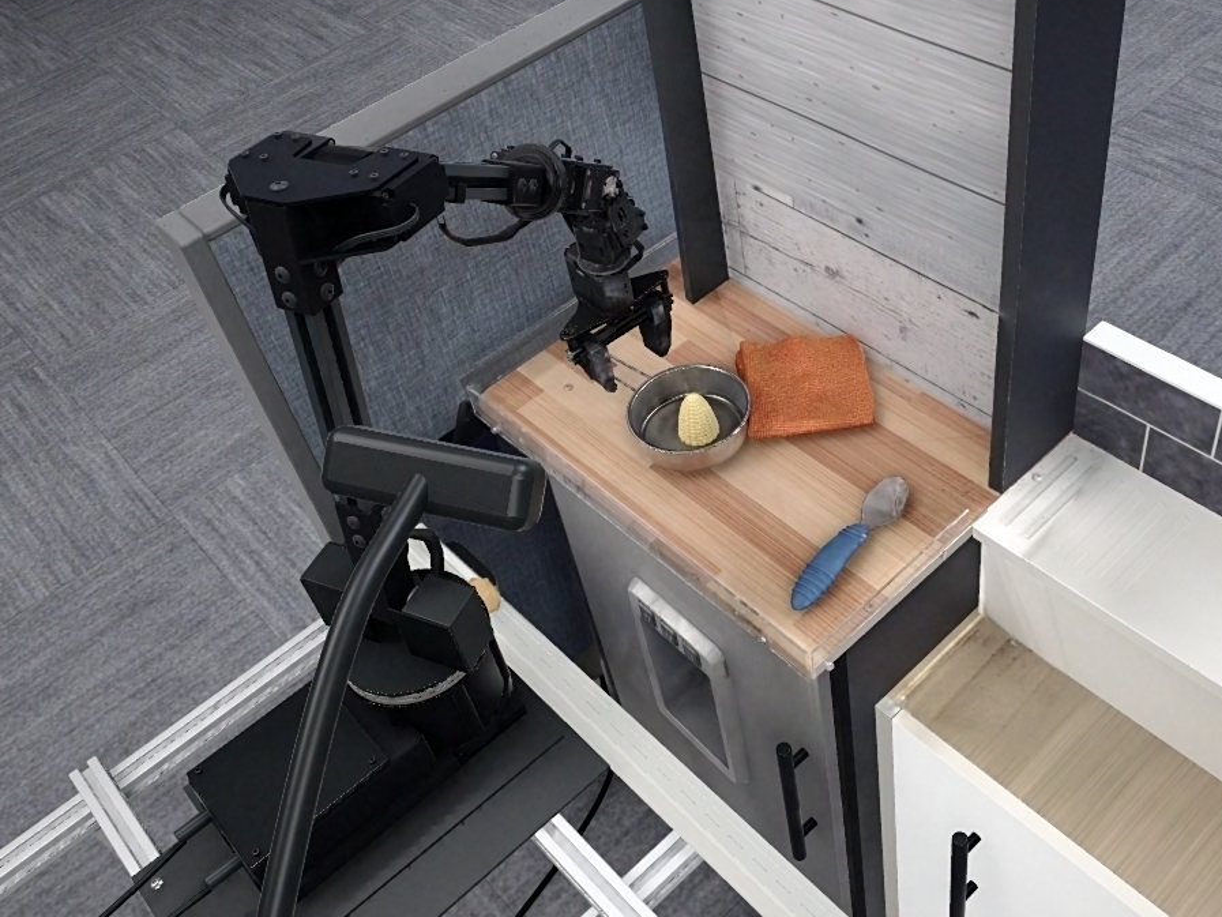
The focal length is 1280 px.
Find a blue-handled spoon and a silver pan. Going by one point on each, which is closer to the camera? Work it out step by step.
Blue-handled spoon: at (812, 587), depth ≈ 86.5 cm
Silver pan: at (657, 410), depth ≈ 101.8 cm
Comparison: 86.5 < 101.8
Answer: blue-handled spoon
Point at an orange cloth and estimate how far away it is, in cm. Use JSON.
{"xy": [786, 399], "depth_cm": 99.7}
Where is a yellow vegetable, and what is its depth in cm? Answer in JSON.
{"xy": [706, 429], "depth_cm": 97.7}
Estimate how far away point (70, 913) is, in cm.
142.8
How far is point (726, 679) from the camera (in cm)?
100.5
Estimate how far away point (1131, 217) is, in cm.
205.4
